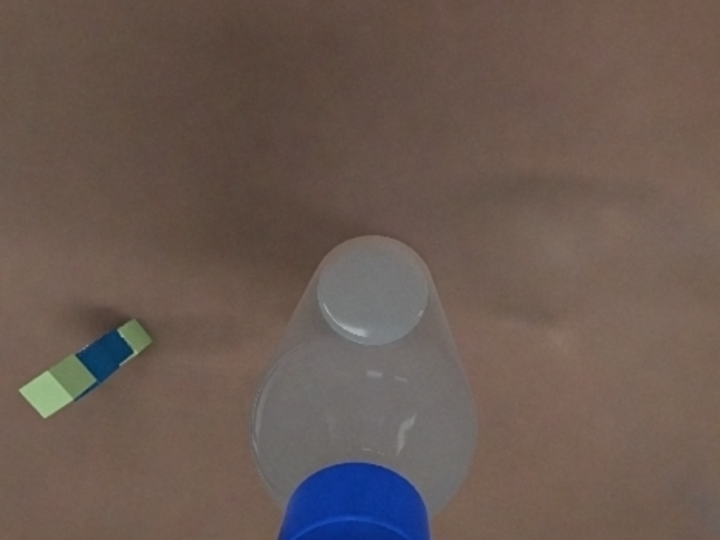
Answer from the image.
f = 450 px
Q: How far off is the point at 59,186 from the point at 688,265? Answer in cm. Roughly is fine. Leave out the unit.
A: 41
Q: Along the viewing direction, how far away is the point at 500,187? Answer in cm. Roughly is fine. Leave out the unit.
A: 28
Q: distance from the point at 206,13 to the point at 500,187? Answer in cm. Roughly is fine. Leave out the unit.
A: 21
